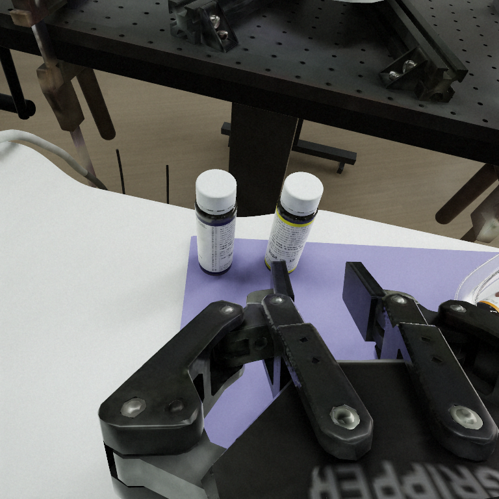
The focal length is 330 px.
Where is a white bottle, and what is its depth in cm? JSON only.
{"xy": [212, 249], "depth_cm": 20.4}
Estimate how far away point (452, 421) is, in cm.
6.9
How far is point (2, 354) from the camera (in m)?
0.191
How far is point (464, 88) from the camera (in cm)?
34.5
